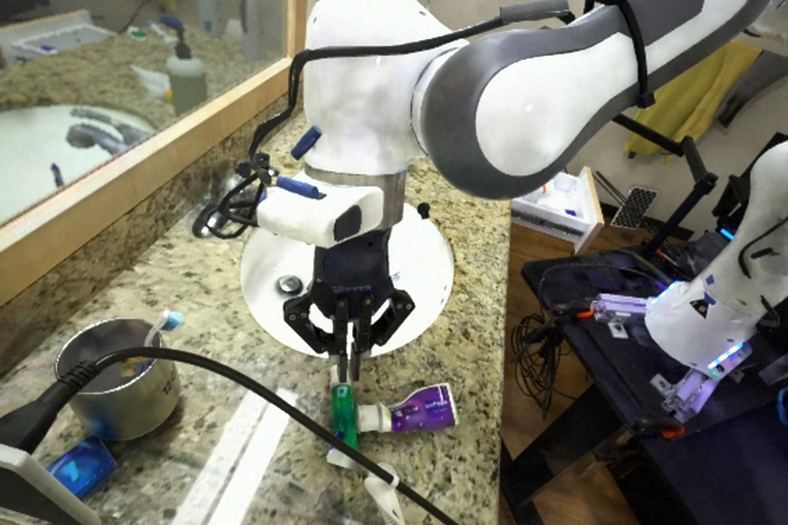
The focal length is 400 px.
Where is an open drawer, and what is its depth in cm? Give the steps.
Position in the image: (528, 215)
Endpoints: (523, 226), (599, 206)
Span in the image = √((599 − 523)² + (226 − 206)²) = 79 px
Real span ≈ 20.6 cm
Depth = focal length × real span / span in the image = 400 × 20.6 / 79 = 104.3 cm
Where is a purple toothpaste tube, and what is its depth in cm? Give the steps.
Position in the image: (430, 408)
Endpoints: (410, 394), (420, 431)
Span in the image = √((420 − 410)² + (431 − 394)²) = 38 px
Real span ≈ 4.5 cm
Depth = focal length × real span / span in the image = 400 × 4.5 / 38 = 47.4 cm
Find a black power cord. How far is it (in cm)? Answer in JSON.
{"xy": [372, 485], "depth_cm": 37.0}
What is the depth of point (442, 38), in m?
0.242
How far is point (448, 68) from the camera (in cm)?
23.0
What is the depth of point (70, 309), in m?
0.483
